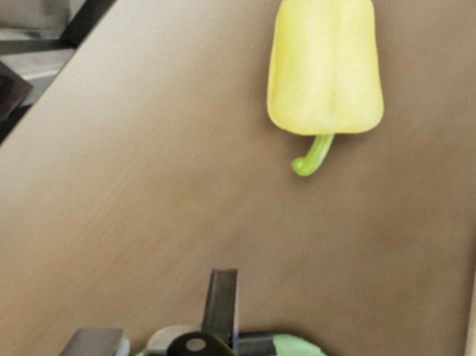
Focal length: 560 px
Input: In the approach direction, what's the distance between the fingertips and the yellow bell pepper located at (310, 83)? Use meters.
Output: roughly 0.055 m
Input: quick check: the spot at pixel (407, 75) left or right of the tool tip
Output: right
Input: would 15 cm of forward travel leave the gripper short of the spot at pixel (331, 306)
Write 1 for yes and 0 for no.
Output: 0
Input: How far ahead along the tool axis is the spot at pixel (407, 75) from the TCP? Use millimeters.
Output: roughly 98 mm
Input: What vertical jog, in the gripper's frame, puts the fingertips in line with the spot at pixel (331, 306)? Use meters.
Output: down by 0.059 m
